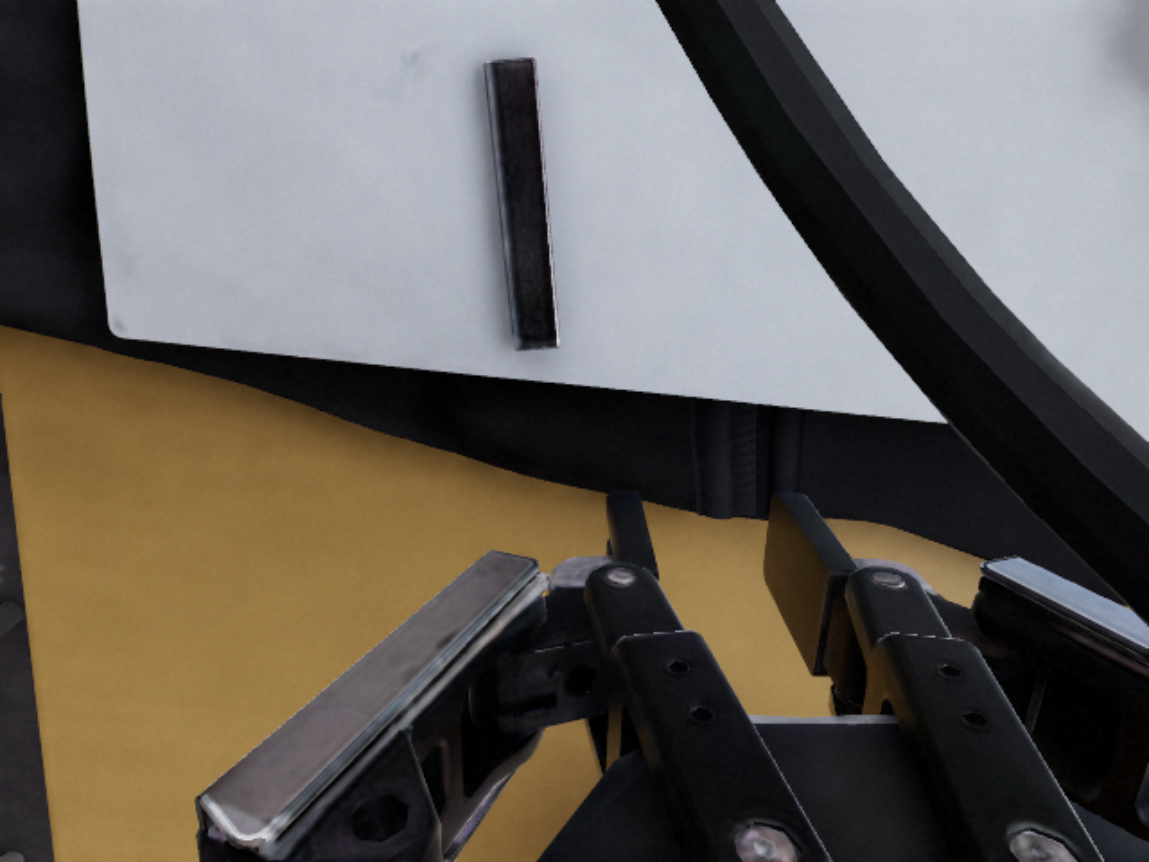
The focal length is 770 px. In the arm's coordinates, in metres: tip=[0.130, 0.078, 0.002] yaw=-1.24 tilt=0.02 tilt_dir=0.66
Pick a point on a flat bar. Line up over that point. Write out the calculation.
Flat bar: at (507, 133)
Going straight down, the gripper lands at: (685, 485)
Error right in the image: about -0.044 m
Error up in the image: about 0.082 m
Image right, in the arm's axes = (cos(yaw), sin(yaw)) = (cos(-1.24), sin(-1.24)) = (0.325, -0.946)
Image up, in the arm's axes = (-sin(yaw), cos(yaw)) = (0.946, 0.325)
Move = error right * image right + error up * image up = -0.044 * (0.325, -0.946) + 0.082 * (0.946, 0.325) = (0.063, 0.068) m
Target = tip + move = (0.130, 0.078) + (0.063, 0.068) = (0.193, 0.146) m
Distance to move = sqrt(0.063^2 + 0.068^2) = 0.093 m
Already lined up (within 0.02 m)? 0.093 >= 0.02, so no
